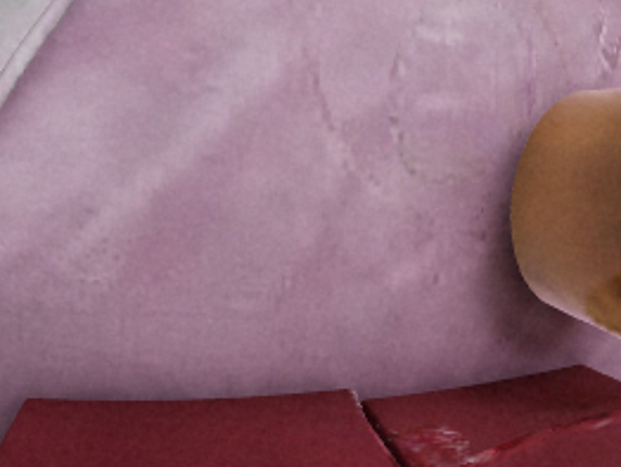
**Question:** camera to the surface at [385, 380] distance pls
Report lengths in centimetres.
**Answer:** ~19.2 centimetres

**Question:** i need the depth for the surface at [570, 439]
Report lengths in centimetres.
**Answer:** ~16.1 centimetres

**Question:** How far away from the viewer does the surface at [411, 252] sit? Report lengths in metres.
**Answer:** ~0.184 metres

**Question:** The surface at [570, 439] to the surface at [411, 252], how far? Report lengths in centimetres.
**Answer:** ~8.8 centimetres

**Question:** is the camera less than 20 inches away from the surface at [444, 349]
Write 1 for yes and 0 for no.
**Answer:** 1

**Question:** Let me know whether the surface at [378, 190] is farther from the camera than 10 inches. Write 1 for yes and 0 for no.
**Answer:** 0

